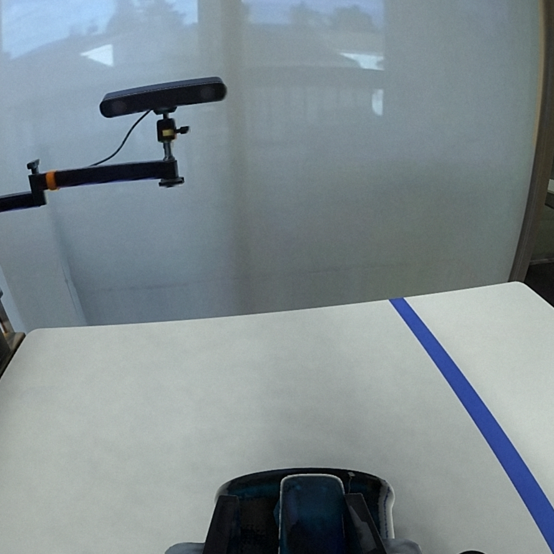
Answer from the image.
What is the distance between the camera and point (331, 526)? 0.099 m
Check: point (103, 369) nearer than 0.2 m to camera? no
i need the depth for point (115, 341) 0.389 m
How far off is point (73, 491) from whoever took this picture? 0.216 m
